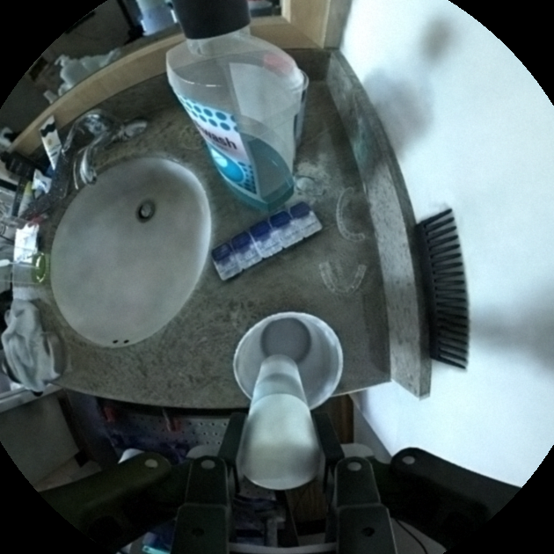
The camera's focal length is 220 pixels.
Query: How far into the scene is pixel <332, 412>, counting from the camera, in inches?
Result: 44in
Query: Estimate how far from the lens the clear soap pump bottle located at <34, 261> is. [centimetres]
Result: 26cm
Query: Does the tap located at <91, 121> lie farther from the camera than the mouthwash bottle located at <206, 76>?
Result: yes
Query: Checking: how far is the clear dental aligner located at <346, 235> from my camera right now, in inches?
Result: 11in
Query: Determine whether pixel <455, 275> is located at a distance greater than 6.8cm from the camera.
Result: yes
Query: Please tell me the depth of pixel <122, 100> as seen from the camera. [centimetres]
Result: 26cm
